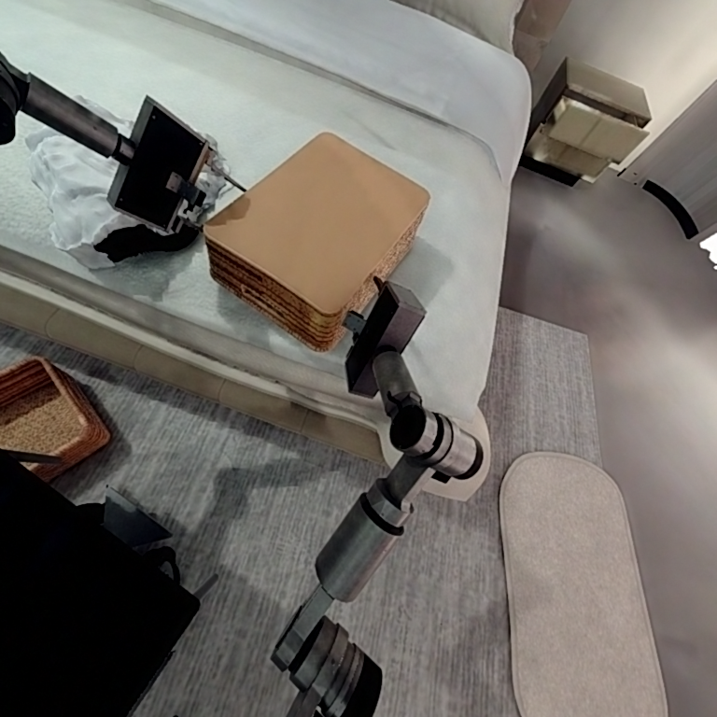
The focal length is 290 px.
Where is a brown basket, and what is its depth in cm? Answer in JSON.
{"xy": [331, 216], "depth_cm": 53.7}
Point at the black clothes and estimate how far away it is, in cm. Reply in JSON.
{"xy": [115, 248], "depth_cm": 53.8}
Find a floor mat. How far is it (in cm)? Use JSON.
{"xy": [559, 611], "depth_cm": 87.7}
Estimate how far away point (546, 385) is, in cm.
120.9
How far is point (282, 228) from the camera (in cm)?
50.9
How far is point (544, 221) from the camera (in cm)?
167.5
